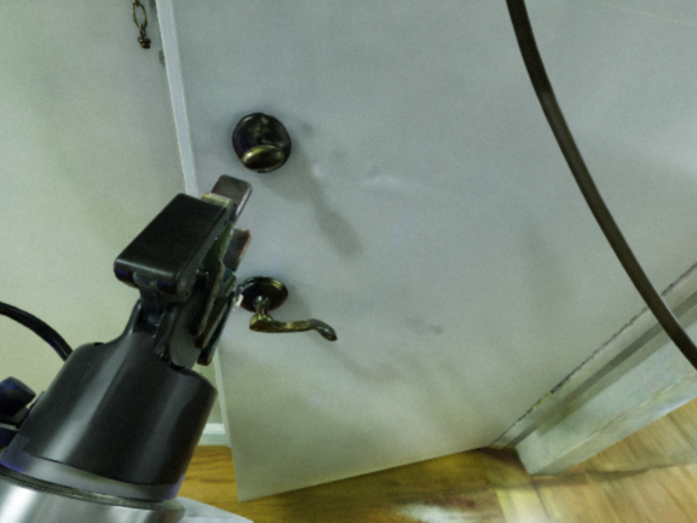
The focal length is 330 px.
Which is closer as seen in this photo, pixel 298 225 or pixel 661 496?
pixel 298 225

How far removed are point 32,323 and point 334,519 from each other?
42.62 inches

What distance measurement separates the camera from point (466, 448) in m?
1.224

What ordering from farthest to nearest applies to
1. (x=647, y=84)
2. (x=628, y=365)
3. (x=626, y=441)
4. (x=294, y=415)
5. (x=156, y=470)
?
(x=626, y=441) → (x=628, y=365) → (x=294, y=415) → (x=647, y=84) → (x=156, y=470)

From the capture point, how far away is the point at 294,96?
0.925ft

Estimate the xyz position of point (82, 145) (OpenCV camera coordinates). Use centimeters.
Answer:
(-37.1, -16.0, 44.0)

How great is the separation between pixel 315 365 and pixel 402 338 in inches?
6.40

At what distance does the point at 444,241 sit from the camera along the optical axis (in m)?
0.454

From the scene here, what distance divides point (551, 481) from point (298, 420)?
108.4 centimetres

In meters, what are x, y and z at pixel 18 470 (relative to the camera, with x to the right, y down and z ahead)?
(-0.125, 0.079, 0.118)

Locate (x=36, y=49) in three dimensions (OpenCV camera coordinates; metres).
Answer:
(-0.364, -0.247, 0.366)

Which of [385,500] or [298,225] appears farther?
[385,500]

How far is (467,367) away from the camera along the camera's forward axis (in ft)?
2.455

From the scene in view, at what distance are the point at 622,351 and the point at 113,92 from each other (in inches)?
47.76

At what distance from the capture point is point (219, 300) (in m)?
0.223

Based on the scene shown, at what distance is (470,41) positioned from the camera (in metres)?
0.292

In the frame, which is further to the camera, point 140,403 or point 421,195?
point 421,195

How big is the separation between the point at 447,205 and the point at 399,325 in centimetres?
23.6

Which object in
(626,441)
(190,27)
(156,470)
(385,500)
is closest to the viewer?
(156,470)

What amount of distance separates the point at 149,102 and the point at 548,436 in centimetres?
143.4

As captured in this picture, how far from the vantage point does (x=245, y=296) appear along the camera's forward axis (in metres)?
0.403

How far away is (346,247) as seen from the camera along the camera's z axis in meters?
0.414

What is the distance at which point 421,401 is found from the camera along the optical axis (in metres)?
0.813
